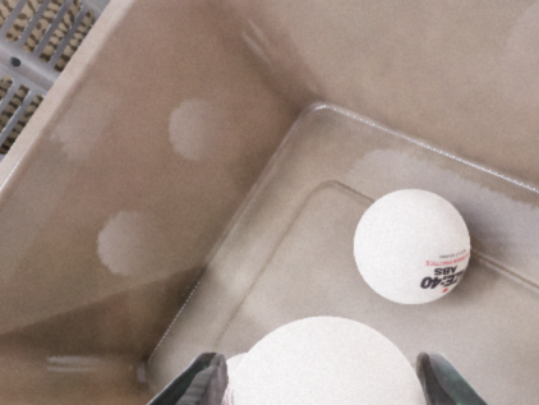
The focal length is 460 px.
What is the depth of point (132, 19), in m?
0.173
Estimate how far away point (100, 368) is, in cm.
21.2
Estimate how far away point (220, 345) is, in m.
0.208
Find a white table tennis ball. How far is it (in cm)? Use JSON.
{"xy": [428, 263], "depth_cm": 14.2}
